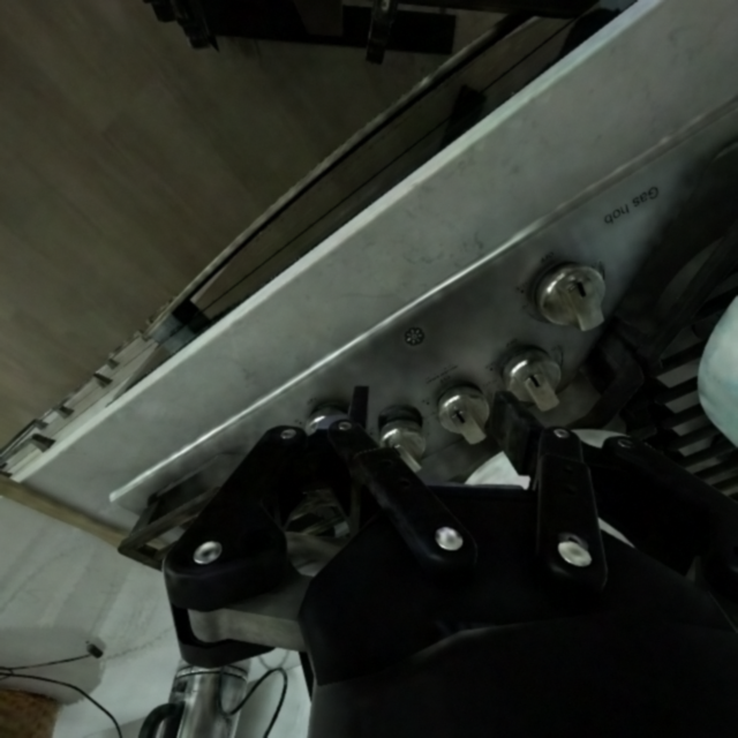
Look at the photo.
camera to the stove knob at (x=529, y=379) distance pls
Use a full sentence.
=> The range from the camera to the stove knob at (x=529, y=379) is 25.8 cm.
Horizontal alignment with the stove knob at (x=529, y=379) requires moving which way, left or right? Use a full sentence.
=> With the gripper as reference, the stove knob at (x=529, y=379) sits to the right.
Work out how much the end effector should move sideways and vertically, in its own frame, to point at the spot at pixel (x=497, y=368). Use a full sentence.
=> To center the spot at pixel (x=497, y=368) on the tool axis, the gripper moves 7.9 cm right and 3.0 cm down.
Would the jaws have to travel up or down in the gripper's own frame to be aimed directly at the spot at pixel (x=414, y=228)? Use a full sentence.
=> In the gripper's own frame, the vertical direction toward the spot at pixel (x=414, y=228) is up.
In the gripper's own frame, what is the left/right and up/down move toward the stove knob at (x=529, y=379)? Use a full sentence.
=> In gripper coordinates, pointing the fingers straight at the stove knob at (x=529, y=379) calls for a shift of 8.9 cm right and 2.4 cm down.
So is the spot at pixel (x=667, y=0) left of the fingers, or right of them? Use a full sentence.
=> Compared with the jaws, the spot at pixel (x=667, y=0) is off to the right.
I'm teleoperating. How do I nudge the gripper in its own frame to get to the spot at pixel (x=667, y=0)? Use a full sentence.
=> Using the gripper's own axes, the move from the fingertips to the spot at pixel (x=667, y=0) is 12.9 cm right, 19.4 cm up and 9.0 cm forward.
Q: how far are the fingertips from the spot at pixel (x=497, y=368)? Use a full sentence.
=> The Euclidean distance from the gripper fingertips to the spot at pixel (x=497, y=368) is 15.0 cm.
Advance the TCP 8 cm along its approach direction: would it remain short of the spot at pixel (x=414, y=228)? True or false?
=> True.
